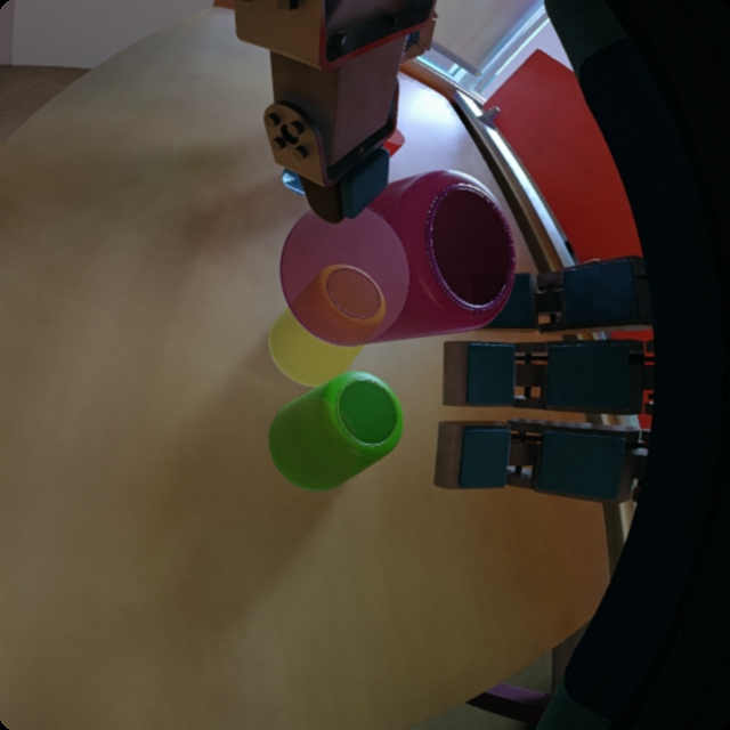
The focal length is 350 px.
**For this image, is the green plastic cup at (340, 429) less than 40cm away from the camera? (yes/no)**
yes

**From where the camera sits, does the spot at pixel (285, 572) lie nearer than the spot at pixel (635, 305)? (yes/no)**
no

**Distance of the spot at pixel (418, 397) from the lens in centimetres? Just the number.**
34.6

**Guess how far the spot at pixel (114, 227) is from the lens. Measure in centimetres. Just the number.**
25.2

